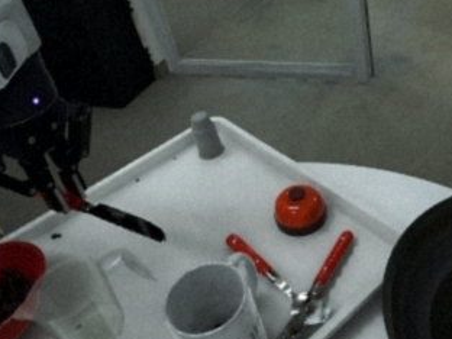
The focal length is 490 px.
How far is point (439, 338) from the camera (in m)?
0.479
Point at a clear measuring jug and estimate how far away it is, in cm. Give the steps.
Pixel: (81, 287)
Endpoints: (49, 268), (124, 321)
Span in pixels = sqrt((124 - 49)^2 + (321 - 268)^2) = 92 px
Actual span: about 10.2 cm
Distance = focal length * actual span / span in pixels = 490 * 10.2 / 92 = 54.3 cm
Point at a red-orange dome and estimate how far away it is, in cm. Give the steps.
Pixel: (291, 202)
Endpoints: (273, 210), (327, 210)
Span in pixels = 327 - 273 = 54 px
Actual span: about 6.9 cm
Distance = focal length * actual span / span in pixels = 490 * 6.9 / 54 = 62.6 cm
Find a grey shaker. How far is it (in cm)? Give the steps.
Pixel: (204, 129)
Endpoints: (194, 114), (214, 157)
Span in pixels = sqrt((214 - 194)^2 + (157 - 114)^2) = 47 px
Actual span: about 7.8 cm
Distance = focal length * actual span / span in pixels = 490 * 7.8 / 47 = 81.3 cm
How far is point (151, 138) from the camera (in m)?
2.248
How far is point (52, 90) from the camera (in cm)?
46.2
